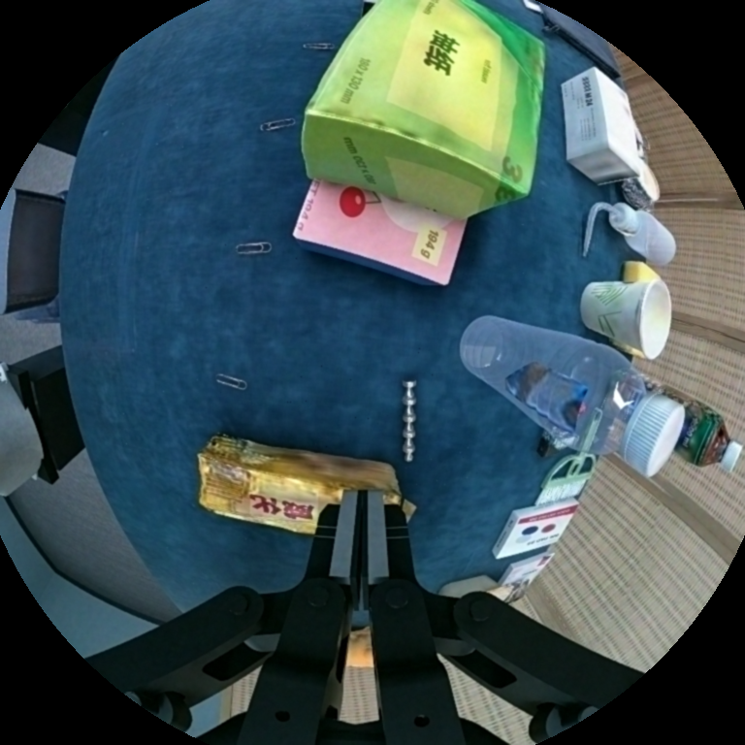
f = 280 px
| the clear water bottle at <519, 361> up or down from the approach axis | up |
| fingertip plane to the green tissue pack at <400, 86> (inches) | 1.1 |
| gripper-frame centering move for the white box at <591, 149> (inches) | right 8.3, up 9.1 |
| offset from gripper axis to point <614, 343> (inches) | right 11.4, up 1.3 |
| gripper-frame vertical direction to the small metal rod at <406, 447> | down |
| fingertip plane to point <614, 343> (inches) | 6.9 |
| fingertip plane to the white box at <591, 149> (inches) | 5.3 |
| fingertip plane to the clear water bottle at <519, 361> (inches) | 2.7 |
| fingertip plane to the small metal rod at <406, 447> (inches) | 5.6 |
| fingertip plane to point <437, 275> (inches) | 4.0 |
